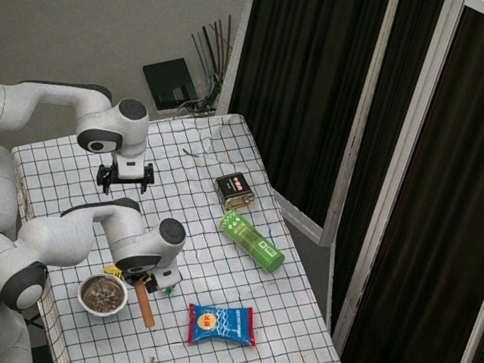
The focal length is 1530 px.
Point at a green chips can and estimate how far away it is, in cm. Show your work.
Pixel: (249, 243)
Edges: (224, 215), (271, 260)
Size in the image = sqrt((271 - 224)^2 + (260 - 215)^2) = 65 px
Real size: about 19.0 cm
Depth = focal length * real size / size in the image = 1530 * 19.0 / 65 = 447.2 cm
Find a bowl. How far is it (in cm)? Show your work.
Pixel: (106, 283)
Edges: (77, 294), (127, 294)
Size in the image = 127 - 77 = 50 px
Real size: about 13.5 cm
Depth = focal length * real size / size in the image = 1530 * 13.5 / 50 = 413.1 cm
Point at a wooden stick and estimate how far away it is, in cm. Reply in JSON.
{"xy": [144, 312], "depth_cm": 391.0}
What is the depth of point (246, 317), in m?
4.117
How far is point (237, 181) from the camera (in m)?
4.361
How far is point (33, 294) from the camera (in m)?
3.288
